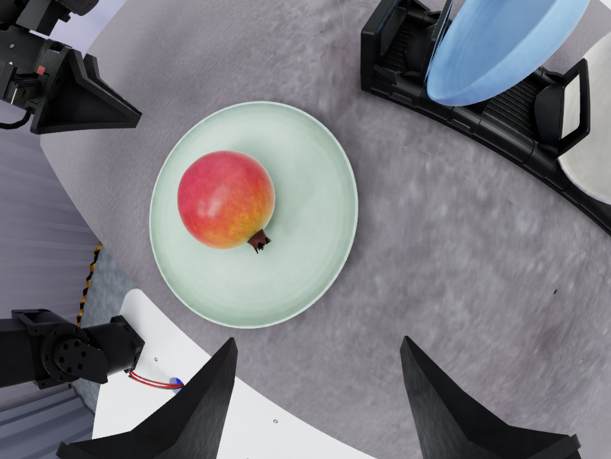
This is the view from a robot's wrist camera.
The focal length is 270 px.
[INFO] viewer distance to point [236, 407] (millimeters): 238
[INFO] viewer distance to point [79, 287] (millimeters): 1188
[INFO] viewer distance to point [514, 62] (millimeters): 81
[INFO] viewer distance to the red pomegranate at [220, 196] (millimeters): 169
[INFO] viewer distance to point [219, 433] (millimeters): 84
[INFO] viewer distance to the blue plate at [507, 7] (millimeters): 131
